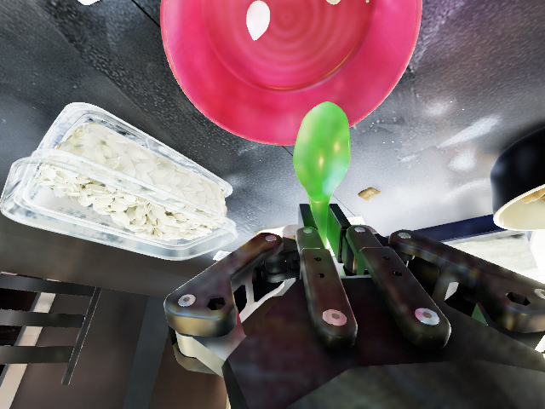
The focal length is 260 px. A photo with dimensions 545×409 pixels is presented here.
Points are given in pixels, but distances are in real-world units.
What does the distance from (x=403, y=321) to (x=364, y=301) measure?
0.049ft

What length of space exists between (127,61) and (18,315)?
4.584ft

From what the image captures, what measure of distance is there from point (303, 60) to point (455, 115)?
13.8 centimetres

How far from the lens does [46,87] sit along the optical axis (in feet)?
0.646

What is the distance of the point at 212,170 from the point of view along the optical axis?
11.28 inches

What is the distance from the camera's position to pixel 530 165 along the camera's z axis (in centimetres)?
20.2

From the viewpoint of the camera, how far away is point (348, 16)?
15.0 centimetres

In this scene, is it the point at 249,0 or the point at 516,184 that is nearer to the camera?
the point at 249,0

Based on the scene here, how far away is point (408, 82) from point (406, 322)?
179 millimetres

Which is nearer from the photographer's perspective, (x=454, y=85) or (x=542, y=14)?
(x=542, y=14)

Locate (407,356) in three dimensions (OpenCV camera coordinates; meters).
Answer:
(0.034, 0.039, 0.067)

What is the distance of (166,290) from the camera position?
2.957ft

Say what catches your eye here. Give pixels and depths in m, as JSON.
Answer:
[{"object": "chair", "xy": [64, 287], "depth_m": 1.174}, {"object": "green spoon", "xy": [319, 145], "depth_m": 0.156}]

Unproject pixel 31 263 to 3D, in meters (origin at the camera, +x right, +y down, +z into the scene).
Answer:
(-0.575, 0.141, 0.625)

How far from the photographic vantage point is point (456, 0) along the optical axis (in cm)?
14.4

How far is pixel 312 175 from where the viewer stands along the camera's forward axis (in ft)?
0.530

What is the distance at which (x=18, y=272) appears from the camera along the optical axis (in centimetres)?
70.0
